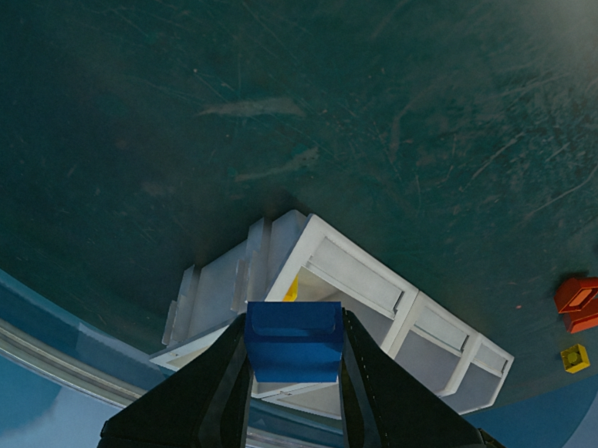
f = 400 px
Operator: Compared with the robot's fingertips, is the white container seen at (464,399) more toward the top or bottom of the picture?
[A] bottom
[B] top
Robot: [A] bottom
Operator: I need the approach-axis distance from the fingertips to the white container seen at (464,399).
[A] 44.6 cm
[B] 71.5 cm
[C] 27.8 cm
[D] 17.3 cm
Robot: [D] 17.3 cm
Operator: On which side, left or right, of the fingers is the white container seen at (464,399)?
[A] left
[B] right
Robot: [B] right
